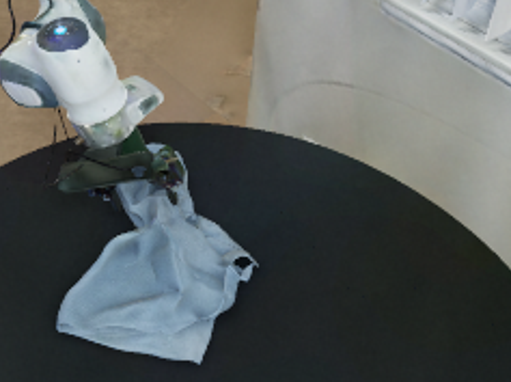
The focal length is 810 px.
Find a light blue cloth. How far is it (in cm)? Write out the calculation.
Location: (145, 296)
Opposite edges: (108, 244), (232, 303)
Apparent size = √((232 − 108)² + (303 − 244)²) = 137 px
Physical size ≈ 20.7 cm
Distance = focal length × physical size ÷ apparent size = 810 × 20.7 ÷ 137 = 122.4 cm
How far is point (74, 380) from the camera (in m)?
1.11
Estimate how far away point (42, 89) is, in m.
1.08
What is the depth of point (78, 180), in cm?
109.5
